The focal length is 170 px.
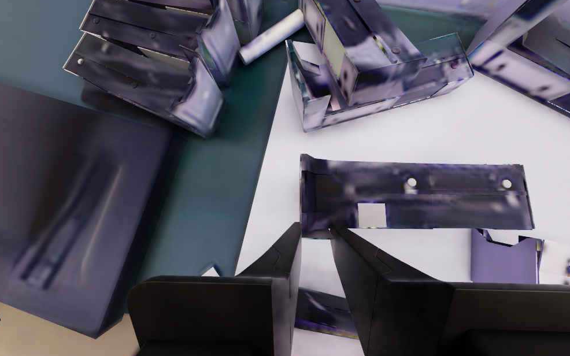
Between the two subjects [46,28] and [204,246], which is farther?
[46,28]

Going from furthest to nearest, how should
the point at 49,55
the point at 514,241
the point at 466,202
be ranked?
1. the point at 49,55
2. the point at 514,241
3. the point at 466,202

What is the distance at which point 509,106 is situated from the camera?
165 millimetres

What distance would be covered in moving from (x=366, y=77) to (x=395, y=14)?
0.162m

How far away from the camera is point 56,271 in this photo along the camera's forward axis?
0.162 meters

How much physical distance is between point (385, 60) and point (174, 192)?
0.213 metres

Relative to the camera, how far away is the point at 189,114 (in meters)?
0.142

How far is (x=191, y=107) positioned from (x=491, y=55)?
274 mm

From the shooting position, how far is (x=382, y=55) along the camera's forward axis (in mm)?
109

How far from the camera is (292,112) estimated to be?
180mm

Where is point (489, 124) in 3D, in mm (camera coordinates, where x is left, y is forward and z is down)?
(-204, 165, -53)

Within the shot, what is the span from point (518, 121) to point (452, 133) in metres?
0.065

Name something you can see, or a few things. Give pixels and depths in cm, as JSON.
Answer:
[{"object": "white tube", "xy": [269, 34], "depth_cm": 17.9}]

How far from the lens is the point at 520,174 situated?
0.115 m

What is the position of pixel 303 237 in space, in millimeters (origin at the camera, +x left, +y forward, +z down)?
(-11, 92, 32)

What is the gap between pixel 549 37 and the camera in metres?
0.140

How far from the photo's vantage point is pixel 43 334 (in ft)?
0.614

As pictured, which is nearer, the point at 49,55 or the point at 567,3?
the point at 567,3
